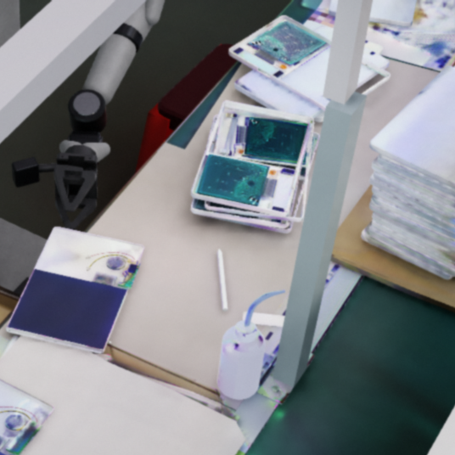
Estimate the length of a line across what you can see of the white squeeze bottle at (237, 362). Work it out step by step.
Actual size ≈ 5.9 cm
Edge pixels: (219, 360), (262, 366)
Apparent size = sqrt((262 - 219)^2 + (366 - 360)^2) = 43 px
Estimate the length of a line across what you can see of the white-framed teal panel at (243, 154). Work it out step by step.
Actual size ≈ 15.8 cm
Edge pixels: (207, 144), (300, 171)
Apparent size = sqrt((300 - 207)^2 + (171 - 144)^2) = 97 px
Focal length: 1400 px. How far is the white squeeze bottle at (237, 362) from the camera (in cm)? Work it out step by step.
Depth = focal length * actual size / apparent size = 1400 * 5.9 / 43 = 192.1 cm
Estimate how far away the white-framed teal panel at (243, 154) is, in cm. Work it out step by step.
Depth = focal length * actual size / apparent size = 1400 * 15.8 / 97 = 228.0 cm
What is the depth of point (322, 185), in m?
1.733
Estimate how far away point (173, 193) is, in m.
2.289
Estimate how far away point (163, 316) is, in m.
2.098
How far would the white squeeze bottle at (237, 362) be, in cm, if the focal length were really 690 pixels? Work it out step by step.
Depth = focal length * actual size / apparent size = 690 * 5.9 / 43 = 94.7 cm
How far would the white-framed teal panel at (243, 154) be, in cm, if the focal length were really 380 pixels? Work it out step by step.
Depth = focal length * actual size / apparent size = 380 * 15.8 / 97 = 61.9 cm
